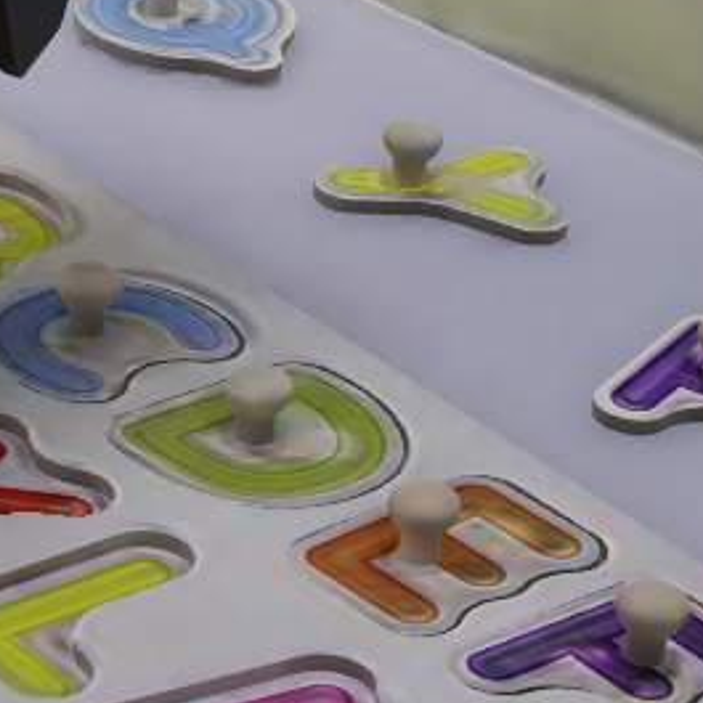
If I'm looking through this camera, how far away is the spot at <600, 534> (m)? Leave out the unit.
0.580

If I'm looking through this camera, how far away is the spot at <216, 449> (m)? Leave out the unit.
0.592

If I'm looking through this camera, how far away is the spot at <14, 242> (m)? Leave out the unit.
0.655

If I'm looking through this camera, how far away is the spot at <582, 277> (m)? Leave out the unit.
0.672

If I'm looking through this camera, how far away is the spot at <447, 43> (m)? Leave out the unit.
0.758

If I'm looking through this camera, how far away is the spot at <635, 152> (m)? Leave out the unit.
0.721

Quick one: depth of the spot at <46, 14> (m)? Leave out the unit.
0.583

